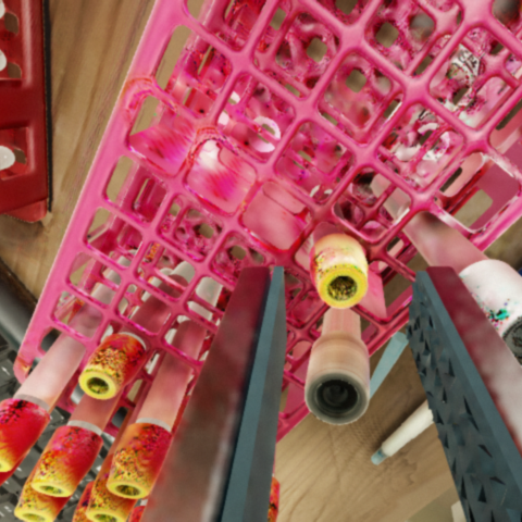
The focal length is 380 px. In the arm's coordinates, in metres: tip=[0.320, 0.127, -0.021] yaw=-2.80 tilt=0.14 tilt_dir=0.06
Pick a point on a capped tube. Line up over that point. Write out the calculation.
Capped tube: pixel (13, 418)
Spot straight below the gripper: (349, 275)
Offset right in the picture ≈ -0.107 m
Offset up in the picture ≈ -0.053 m
Picture right, in the arm's axes = (cos(yaw), sin(yaw)) = (cos(-2.80), sin(-2.80)) = (-0.942, -0.335)
Picture up, in the arm's axes = (-sin(yaw), cos(yaw)) = (0.335, -0.942)
Move = offset right × picture right + offset up × picture up = -0.107 × (-0.942, -0.335) + (-0.053) × (0.335, -0.942) = (0.083, 0.086) m
New position = tip + move = (0.320, 0.127) + (0.083, 0.086) = (0.403, 0.213) m
Length of the move = √(0.083² + 0.086²) = 0.120 m
Lined up before the move (within 0.02 m)? 0.120 ≥ 0.02, so no
